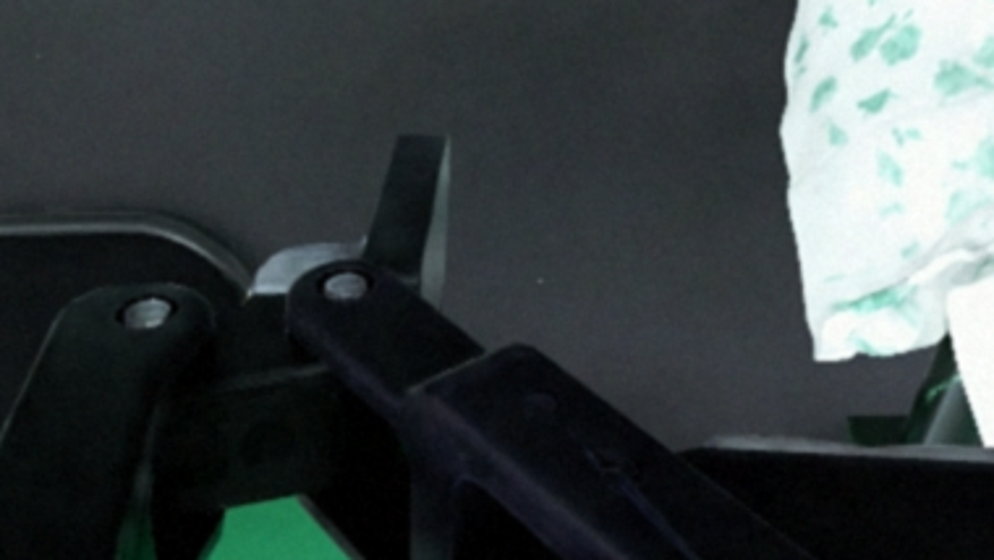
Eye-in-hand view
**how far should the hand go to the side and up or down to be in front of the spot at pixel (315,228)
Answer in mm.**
The end effector points straight at the spot at pixel (315,228) after shifting 137 mm to the left and 179 mm down.

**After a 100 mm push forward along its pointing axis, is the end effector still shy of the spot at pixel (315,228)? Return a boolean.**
True

